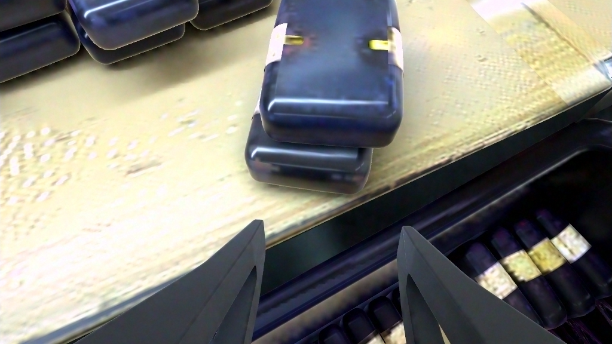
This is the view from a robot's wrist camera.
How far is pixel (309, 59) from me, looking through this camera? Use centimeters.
14.8 centimeters
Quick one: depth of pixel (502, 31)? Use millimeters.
228 millimeters
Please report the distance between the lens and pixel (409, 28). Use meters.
0.231 meters
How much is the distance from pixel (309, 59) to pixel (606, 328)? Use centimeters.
38.1 centimeters
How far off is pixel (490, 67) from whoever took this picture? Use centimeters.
21.3 centimeters
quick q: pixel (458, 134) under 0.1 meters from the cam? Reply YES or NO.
NO
